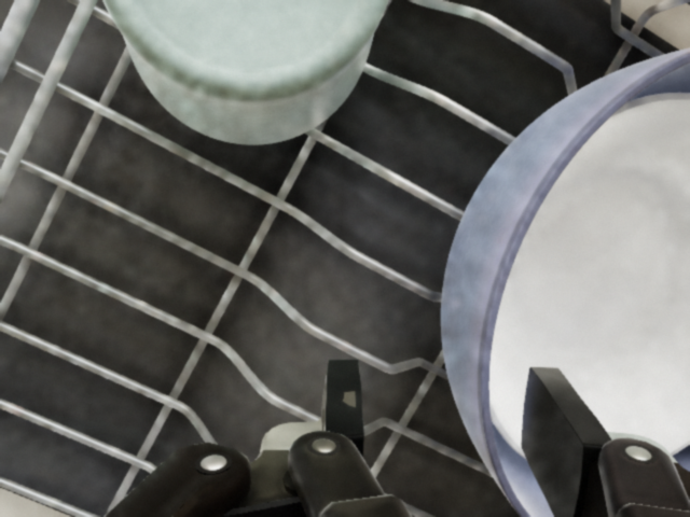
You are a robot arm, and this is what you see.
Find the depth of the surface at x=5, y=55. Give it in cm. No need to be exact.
18
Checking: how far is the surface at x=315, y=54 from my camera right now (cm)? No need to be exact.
13
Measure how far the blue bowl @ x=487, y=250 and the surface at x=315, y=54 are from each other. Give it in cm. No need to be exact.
8
